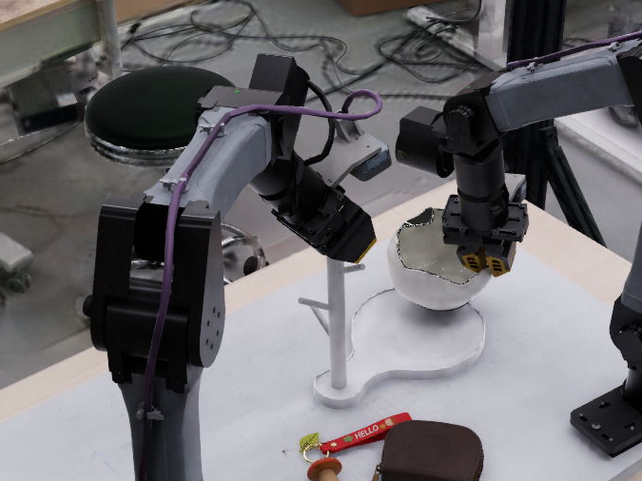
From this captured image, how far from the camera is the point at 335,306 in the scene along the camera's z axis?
53.75 inches

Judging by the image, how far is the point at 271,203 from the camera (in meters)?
1.217

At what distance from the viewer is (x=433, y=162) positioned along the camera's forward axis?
140.0cm

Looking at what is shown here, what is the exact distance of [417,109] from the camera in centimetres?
142.5

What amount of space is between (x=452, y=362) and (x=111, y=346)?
62.5 cm

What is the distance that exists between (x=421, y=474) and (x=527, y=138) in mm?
1382

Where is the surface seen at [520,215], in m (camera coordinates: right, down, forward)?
(0.239, -0.030, 1.443)

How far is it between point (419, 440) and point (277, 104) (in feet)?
1.489

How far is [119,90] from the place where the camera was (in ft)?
7.617

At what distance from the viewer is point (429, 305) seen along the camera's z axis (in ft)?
4.911

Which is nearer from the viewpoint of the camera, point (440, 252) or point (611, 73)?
point (611, 73)

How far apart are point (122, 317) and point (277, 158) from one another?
28.0 cm

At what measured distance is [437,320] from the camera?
1539 millimetres

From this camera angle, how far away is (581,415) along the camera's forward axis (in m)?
1.379

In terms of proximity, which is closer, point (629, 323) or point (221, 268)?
point (221, 268)

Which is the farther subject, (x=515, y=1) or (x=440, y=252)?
(x=515, y=1)

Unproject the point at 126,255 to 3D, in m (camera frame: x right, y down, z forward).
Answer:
(-0.150, 0.011, 0.925)
